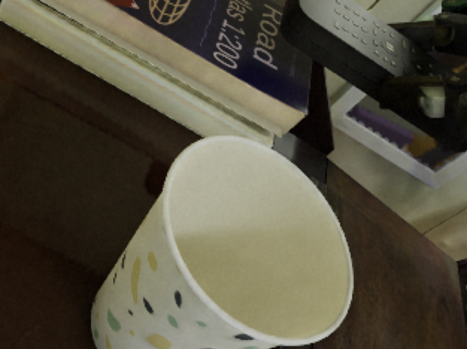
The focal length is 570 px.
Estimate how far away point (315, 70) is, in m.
0.807
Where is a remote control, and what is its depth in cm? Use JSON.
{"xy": [303, 20], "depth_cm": 34.9}
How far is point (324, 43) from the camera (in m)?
0.357
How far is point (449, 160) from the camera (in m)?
1.413
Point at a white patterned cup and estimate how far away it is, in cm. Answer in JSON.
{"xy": [188, 307], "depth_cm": 20.2}
